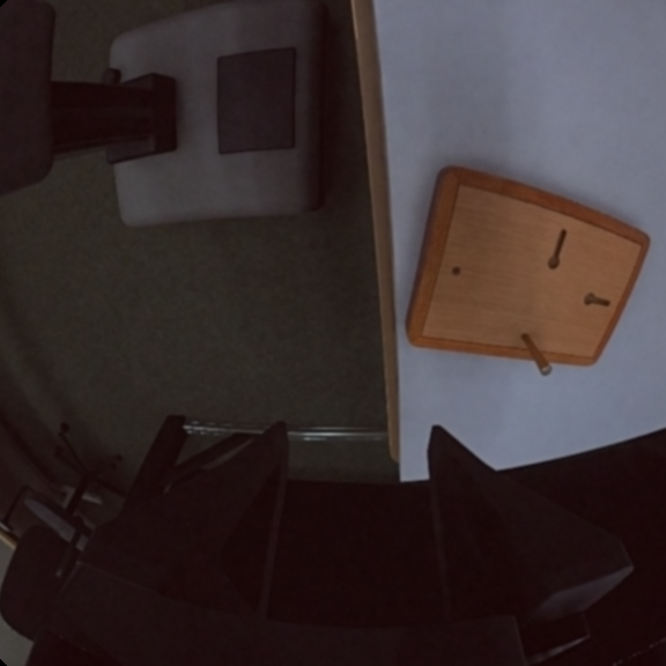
pixel (463, 61) lateral side vs the fingertips = Right.
pixel (466, 316) offset from the jaw tips along pointing direction = 0.11 m.
sideways offset of pixel (615, 368) from fingertips = Right 0.25 m.
pixel (615, 368) depth along approach from the gripper tips = 0.14 m.
fingertips to pixel (463, 61) along approach axis = 0.11 m.
